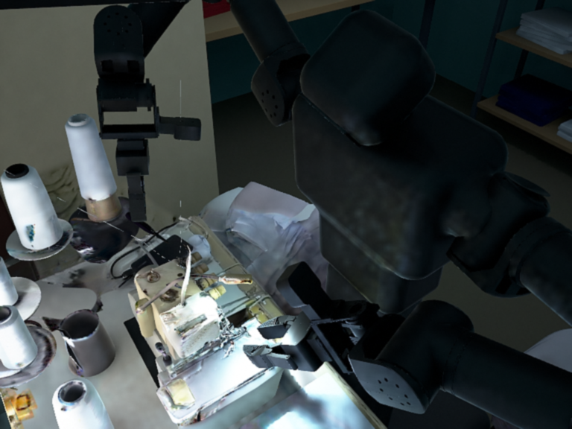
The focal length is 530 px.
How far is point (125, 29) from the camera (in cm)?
86.6
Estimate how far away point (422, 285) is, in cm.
96.3
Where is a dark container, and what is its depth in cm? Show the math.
Location: (98, 357)
Endpoints: (69, 314), (99, 373)
Span in pixels = √((99 - 69)² + (373 - 314)²) = 66 px
Real span ≈ 12.3 cm
Distance = focal length · real span / span in pixels = 530 · 12.3 / 66 = 98.8 cm
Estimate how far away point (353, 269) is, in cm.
99.7
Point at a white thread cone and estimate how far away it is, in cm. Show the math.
Location: (81, 129)
Endpoints: (73, 115), (101, 199)
Span in pixels = √((101 - 73)² + (199 - 115)²) = 89 px
Real span ≈ 17.0 cm
Distance = focal length · real span / span in pixels = 530 · 17.0 / 89 = 101.2 cm
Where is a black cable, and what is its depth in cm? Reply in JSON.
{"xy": [122, 275], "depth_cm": 115.5}
